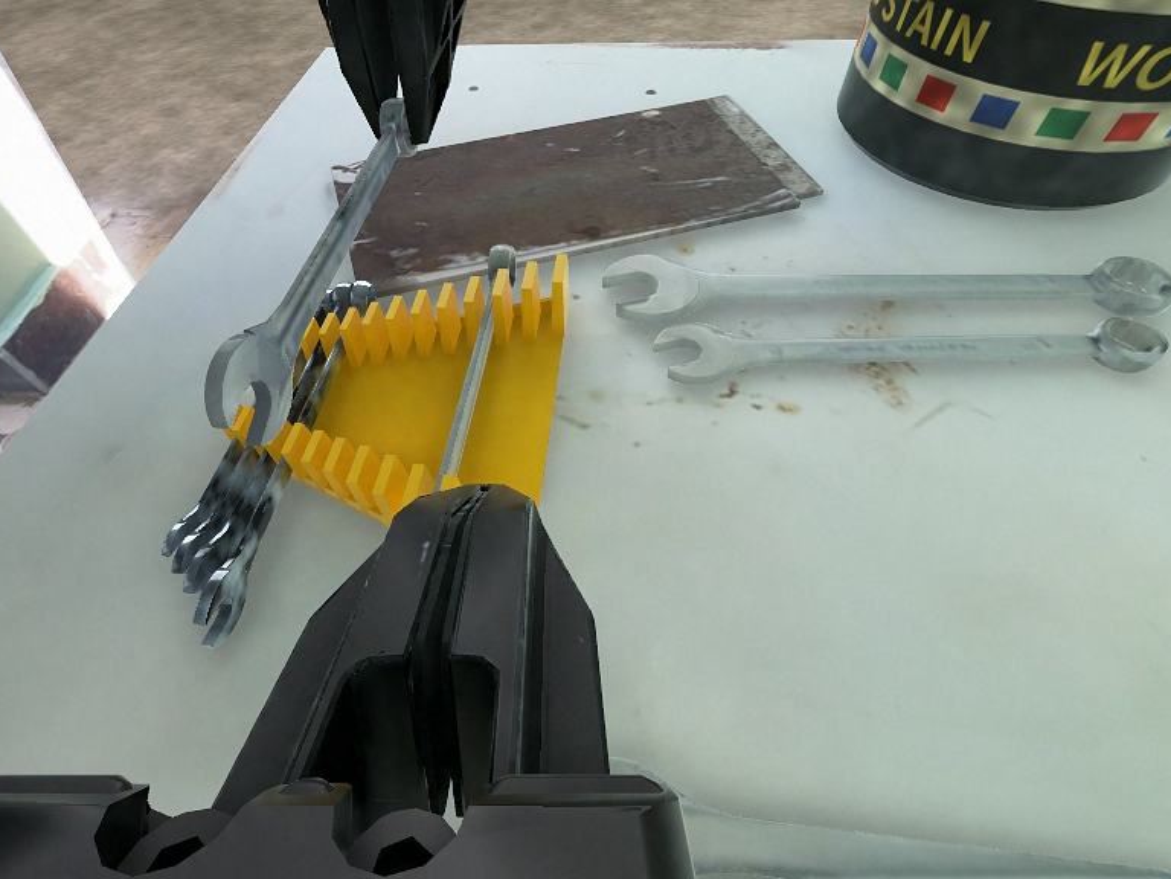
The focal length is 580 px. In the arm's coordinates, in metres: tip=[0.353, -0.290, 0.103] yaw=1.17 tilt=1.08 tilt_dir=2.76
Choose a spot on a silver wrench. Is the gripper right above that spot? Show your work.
Silver wrench: at (227, 591)
Where the gripper would land: (513, 608)
Gap right in the picture ≈ -0.070 m
Gap up in the picture ≈ 0.000 m
Picture right, in the arm's axes = (cos(yaw), sin(yaw)) = (cos(1.17), sin(1.17)) = (0.390, 0.921)
Picture up, in the arm's axes = (-sin(yaw), cos(yaw)) = (-0.921, 0.390)
Move = gap right × picture right + gap up × picture up = -0.070 × (0.390, 0.921) + 0.000 × (-0.921, 0.390) = (-0.027, -0.064) m
New position = tip + move = (0.353, -0.290) + (-0.027, -0.064) = (0.326, -0.354) m
Distance to move = √((-0.027)² + (-0.064)²) = 0.069 m
Lined up (within 0.02 m)? 0.069 ≥ 0.02, so no
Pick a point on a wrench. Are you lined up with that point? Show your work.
Wrench: at (723, 350)
Where the gripper would land: (513, 608)
Gap right in the picture ≈ 0.070 m
Gap up in the picture ≈ 0.088 m
Picture right, in the arm's axes = (cos(yaw), sin(yaw)) = (cos(1.17), sin(1.17)) = (0.390, 0.921)
Picture up, in the arm's axes = (-sin(yaw), cos(yaw)) = (-0.921, 0.390)
Move = gap right × picture right + gap up × picture up = 0.070 × (0.390, 0.921) + 0.088 × (-0.921, 0.390) = (-0.054, 0.099) m
New position = tip + move = (0.353, -0.290) + (-0.054, 0.099) = (0.299, -0.191) m
Distance to move = √((-0.054)² + 0.099²) = 0.113 m
Lined up (within 0.02 m)? 0.113 ≥ 0.02, so no
